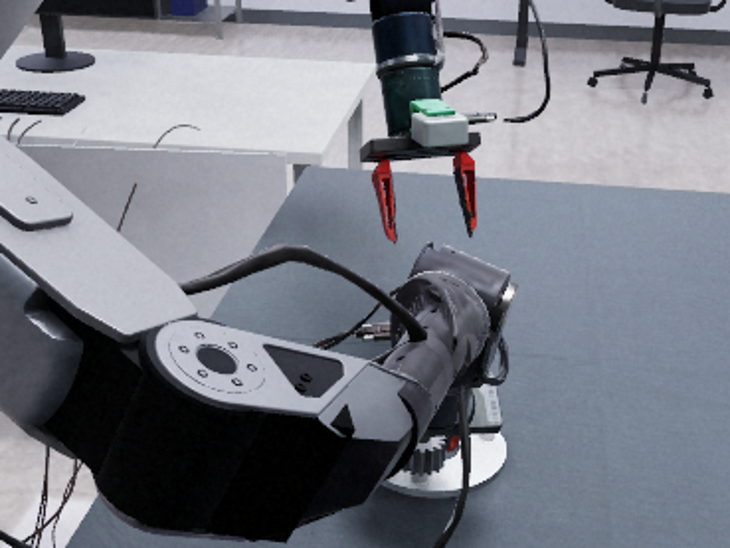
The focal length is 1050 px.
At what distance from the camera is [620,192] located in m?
1.585

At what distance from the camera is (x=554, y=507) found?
89.0 centimetres

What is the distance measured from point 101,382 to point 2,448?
2248 mm

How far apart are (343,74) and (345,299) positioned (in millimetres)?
1579

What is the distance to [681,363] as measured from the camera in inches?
43.96

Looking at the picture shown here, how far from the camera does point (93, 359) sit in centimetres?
45.6

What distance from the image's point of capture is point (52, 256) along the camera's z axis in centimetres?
46.8

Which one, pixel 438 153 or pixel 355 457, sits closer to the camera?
pixel 355 457

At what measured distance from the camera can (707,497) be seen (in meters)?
0.901

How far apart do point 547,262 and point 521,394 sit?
336 millimetres

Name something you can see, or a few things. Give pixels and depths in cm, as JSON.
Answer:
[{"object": "keyboard", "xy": [44, 105], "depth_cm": 240.1}]

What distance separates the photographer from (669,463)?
947 millimetres

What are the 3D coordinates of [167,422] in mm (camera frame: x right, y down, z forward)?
(-82, 62, 439)

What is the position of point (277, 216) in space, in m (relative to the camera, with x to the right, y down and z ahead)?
(-0.121, -0.079, 1.493)

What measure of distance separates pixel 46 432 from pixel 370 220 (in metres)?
1.025

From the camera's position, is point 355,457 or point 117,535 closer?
point 355,457

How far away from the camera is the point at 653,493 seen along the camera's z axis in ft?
2.975
